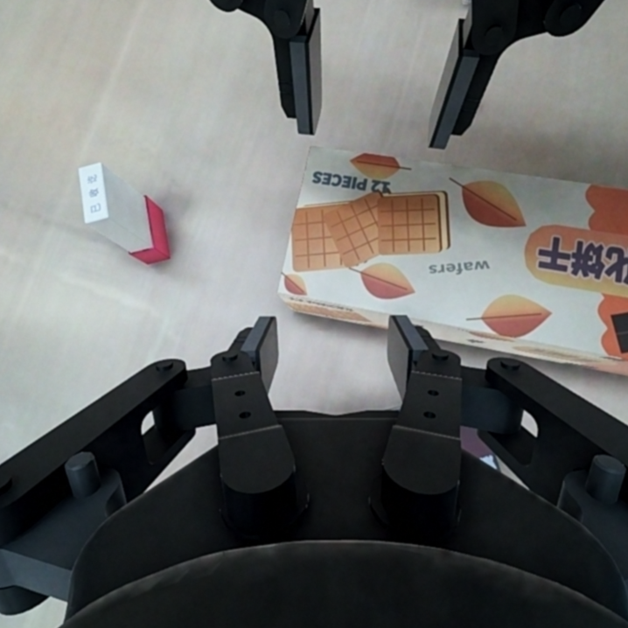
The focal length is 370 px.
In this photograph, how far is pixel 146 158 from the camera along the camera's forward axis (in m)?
0.274

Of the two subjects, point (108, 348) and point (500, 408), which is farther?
point (108, 348)

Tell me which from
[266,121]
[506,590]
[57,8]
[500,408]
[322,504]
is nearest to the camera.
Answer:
[506,590]

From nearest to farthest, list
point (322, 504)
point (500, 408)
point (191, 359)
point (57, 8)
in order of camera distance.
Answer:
point (322, 504)
point (500, 408)
point (191, 359)
point (57, 8)

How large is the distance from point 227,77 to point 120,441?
0.285 meters

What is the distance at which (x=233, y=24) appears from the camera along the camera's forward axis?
28.6 centimetres

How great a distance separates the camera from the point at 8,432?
24.9cm

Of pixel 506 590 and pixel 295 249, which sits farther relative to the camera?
pixel 295 249

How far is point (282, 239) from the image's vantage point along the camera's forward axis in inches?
9.99

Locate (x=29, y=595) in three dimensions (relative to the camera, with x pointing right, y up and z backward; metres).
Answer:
(-0.053, -0.052, -0.069)

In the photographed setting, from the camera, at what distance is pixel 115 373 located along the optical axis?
24.9 cm

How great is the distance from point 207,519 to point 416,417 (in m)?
0.043

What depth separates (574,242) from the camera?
181 millimetres

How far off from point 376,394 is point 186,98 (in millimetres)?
258

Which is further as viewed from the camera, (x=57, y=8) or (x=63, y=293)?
(x=57, y=8)

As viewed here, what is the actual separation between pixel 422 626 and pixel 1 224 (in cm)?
35.9

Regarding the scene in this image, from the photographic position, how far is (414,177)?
0.637 ft

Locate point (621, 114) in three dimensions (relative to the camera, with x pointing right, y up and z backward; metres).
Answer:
(0.207, 0.135, -0.247)

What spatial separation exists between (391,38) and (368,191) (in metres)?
0.161

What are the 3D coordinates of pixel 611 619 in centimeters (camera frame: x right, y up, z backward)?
(2.2, -2.3, -2.7)

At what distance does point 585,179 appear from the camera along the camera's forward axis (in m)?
0.242

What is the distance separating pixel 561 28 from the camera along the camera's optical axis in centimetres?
10.5

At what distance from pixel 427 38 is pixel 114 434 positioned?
32.1 cm
